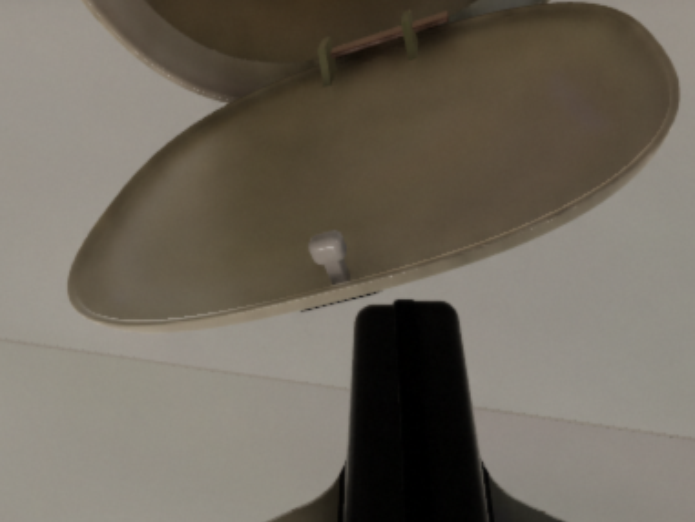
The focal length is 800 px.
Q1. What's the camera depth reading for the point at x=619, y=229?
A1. 41.7 cm.

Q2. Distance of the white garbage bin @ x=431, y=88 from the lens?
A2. 16.9 cm.

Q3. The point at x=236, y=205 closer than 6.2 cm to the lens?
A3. No.

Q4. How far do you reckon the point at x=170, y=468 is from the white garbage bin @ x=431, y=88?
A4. 48.1 cm.

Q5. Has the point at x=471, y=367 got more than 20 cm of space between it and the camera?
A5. Yes.

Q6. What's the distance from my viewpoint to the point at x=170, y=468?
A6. 58.7 cm.

